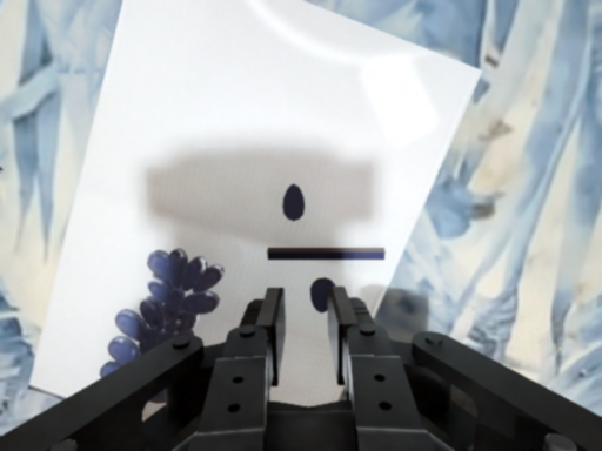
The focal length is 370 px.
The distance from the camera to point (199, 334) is 17.6 centimetres.
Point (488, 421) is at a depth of 8.4 centimetres.
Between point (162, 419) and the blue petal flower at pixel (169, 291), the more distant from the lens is the blue petal flower at pixel (169, 291).
